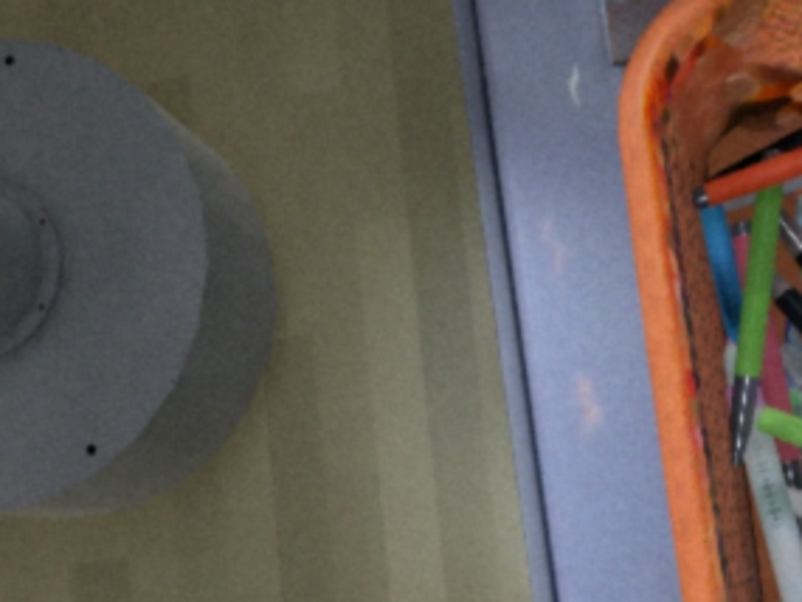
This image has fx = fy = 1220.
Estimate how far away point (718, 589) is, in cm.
34.0
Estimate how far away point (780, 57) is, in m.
0.390
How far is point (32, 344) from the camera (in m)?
1.268
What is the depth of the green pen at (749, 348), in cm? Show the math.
Real span ≈ 9.3 cm
Opposite edges: (735, 466), (770, 188)
Apparent span = √((770 - 735)² + (466 - 188)²) = 280 px
Depth = focal length × real span / apparent span = 1220 × 9.3 / 280 = 40.5 cm
